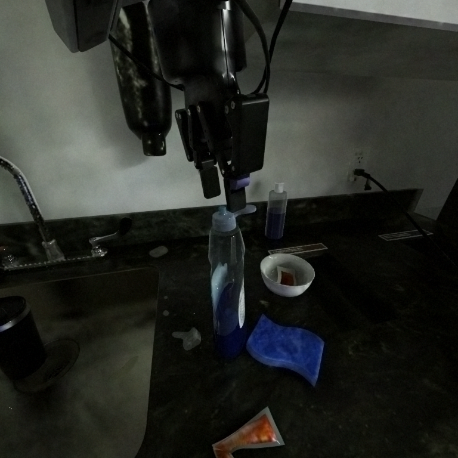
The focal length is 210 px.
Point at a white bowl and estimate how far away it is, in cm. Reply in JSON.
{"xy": [294, 262], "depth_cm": 49.9}
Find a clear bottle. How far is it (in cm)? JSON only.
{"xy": [274, 211], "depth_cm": 62.5}
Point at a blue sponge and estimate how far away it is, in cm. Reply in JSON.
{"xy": [282, 353], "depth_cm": 32.1}
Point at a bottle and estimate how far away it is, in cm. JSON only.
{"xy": [228, 254], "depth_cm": 25.1}
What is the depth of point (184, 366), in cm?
32.2
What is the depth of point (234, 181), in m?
0.194
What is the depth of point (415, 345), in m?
0.352
